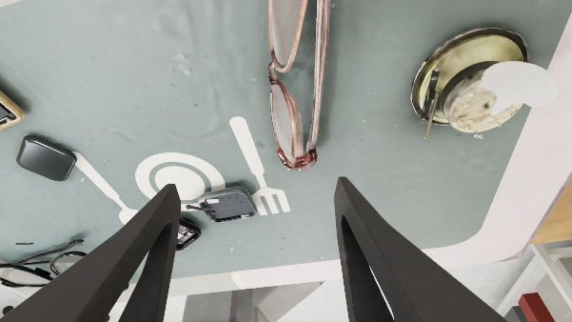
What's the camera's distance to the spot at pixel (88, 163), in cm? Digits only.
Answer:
23.2
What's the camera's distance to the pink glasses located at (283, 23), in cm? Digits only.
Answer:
14.9
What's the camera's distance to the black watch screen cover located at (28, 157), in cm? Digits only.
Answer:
22.0
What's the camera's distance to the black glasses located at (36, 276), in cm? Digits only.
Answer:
34.2
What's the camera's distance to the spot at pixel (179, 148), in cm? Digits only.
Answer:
22.5
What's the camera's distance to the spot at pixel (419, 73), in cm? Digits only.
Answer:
18.6
